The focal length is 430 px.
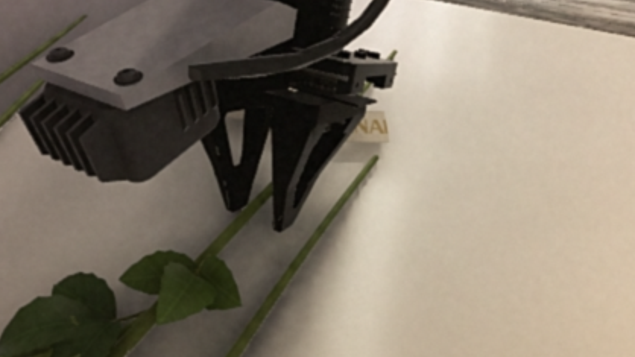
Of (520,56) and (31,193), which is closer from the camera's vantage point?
(31,193)

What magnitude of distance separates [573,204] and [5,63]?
42.5 centimetres

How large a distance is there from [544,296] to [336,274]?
11.2 centimetres

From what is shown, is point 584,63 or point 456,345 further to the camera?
point 584,63

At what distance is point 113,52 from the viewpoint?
135mm

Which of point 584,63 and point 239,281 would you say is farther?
point 584,63

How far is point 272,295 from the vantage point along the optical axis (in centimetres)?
20.7

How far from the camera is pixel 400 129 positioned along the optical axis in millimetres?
314

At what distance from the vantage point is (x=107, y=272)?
228 mm

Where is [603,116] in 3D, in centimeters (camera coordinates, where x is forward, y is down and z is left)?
(34.0, -5.1, -23.2)

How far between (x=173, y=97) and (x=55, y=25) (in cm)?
31.6

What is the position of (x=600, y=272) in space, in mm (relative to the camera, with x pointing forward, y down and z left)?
(244, 53, -161)

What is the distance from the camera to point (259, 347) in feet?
0.682

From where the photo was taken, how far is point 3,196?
0.839 ft

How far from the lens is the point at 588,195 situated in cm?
28.3

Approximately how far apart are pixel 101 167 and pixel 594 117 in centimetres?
35.9

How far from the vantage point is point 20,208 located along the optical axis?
0.823 feet
